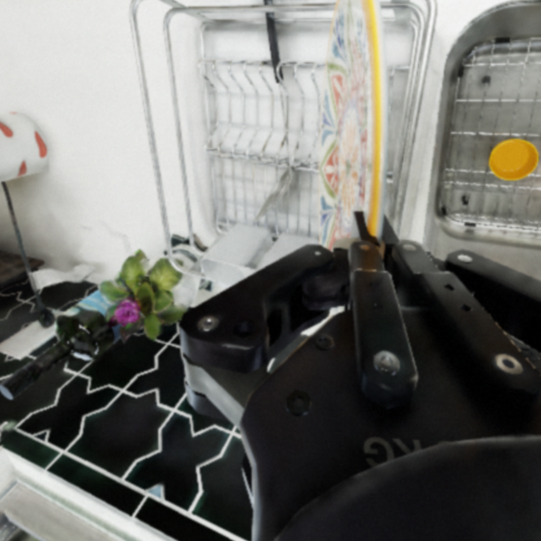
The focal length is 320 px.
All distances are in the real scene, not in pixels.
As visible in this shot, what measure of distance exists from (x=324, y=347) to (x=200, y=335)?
0.030m

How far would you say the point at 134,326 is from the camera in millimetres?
593

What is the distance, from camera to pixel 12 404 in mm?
643

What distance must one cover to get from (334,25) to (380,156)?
190mm

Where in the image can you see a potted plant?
[156,299]

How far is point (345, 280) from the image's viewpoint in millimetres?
118

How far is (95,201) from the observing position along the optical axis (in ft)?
2.447

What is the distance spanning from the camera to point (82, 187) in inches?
29.11

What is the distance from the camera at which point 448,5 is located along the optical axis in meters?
0.283

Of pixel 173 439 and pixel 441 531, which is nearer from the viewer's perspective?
pixel 441 531

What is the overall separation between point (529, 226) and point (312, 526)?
0.762 m

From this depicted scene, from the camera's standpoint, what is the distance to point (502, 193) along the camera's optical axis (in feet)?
1.869

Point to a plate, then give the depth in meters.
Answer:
[344,83], 0.240 meters

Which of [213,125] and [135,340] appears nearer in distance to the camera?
[213,125]

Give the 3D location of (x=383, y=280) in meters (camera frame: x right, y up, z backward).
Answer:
(0.035, 0.000, -0.093)

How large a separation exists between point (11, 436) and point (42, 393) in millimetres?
69

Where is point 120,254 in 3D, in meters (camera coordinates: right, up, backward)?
(-0.338, 0.065, -0.809)

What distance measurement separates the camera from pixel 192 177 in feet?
1.926
